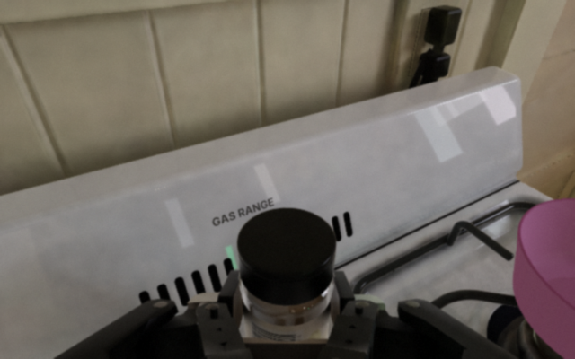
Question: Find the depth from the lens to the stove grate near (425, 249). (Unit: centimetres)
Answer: The stove grate near (425, 249) sits about 31.6 centimetres away.

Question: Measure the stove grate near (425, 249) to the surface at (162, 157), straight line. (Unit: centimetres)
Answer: roughly 22.2 centimetres

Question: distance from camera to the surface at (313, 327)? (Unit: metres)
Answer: That's 0.171 metres.

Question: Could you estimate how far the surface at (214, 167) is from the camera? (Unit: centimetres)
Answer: The camera is 23.8 centimetres from the surface at (214, 167).

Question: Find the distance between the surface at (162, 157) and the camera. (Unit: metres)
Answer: The surface at (162, 157) sits about 0.242 metres away.

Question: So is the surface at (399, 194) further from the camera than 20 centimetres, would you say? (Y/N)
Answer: Y

